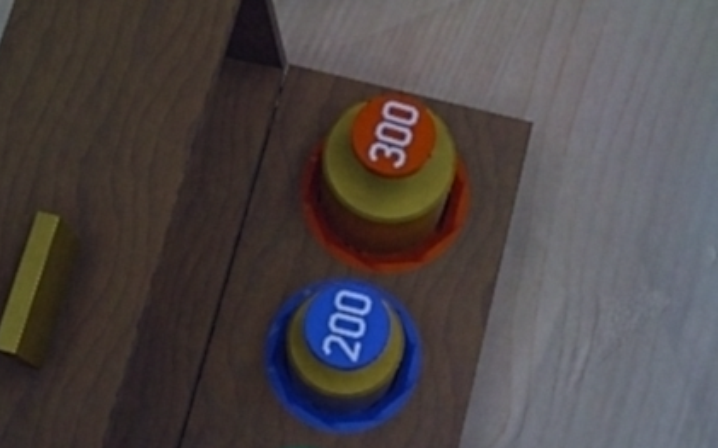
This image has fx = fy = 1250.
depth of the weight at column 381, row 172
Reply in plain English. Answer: The weight at column 381, row 172 is at a depth of 309 mm.
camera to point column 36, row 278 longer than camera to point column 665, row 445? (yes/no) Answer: no
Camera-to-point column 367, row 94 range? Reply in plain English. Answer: From the lens, point column 367, row 94 is about 361 mm away.
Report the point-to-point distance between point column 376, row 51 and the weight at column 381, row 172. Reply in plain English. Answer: The segment joining point column 376, row 51 and the weight at column 381, row 172 has a length of 94 mm.
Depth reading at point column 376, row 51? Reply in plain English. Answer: The distance between the lens and point column 376, row 51 is 394 mm.
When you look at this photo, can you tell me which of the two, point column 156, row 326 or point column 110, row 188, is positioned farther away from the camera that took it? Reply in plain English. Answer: As for point column 156, row 326 and point column 110, row 188, the farther away is point column 156, row 326.
